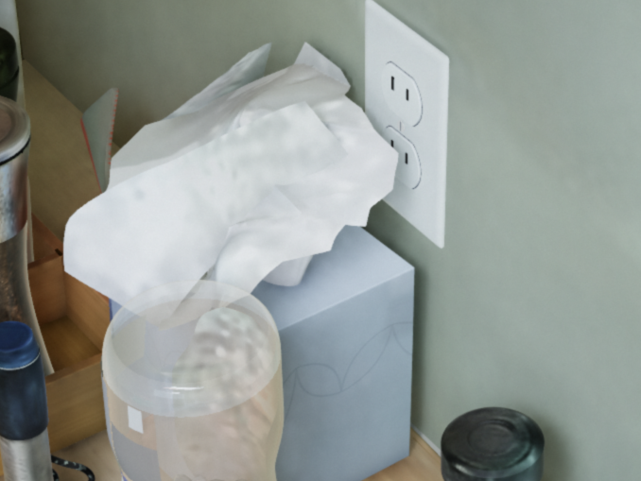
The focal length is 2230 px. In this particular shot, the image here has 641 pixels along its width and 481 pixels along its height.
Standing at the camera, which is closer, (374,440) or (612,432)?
(612,432)

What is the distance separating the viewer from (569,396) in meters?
1.094

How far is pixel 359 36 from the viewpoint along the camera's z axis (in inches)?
45.07

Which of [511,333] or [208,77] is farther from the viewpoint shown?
[208,77]

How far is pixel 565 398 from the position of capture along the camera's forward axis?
109.8 centimetres

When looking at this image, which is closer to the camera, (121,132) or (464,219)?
(464,219)

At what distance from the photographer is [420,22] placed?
108.9 cm

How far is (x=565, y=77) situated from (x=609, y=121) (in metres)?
0.032

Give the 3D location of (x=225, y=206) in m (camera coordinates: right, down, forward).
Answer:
(-0.046, -0.016, 1.081)

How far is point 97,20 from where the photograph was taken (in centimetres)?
142.5

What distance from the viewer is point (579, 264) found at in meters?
1.044

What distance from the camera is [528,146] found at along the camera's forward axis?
1.045 metres

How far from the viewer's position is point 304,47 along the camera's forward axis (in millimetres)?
1185

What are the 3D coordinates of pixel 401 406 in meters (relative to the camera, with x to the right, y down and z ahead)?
(0.044, 0.090, 1.197)

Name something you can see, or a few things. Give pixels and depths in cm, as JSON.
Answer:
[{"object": "clear plastic container", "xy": [202, 430], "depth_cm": 99.0}, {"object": "crumpled white tissue", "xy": [228, 219], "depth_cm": 108.2}]

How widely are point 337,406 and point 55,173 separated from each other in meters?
0.361

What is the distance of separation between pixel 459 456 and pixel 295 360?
11.6cm

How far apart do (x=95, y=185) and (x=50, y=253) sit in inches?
5.43
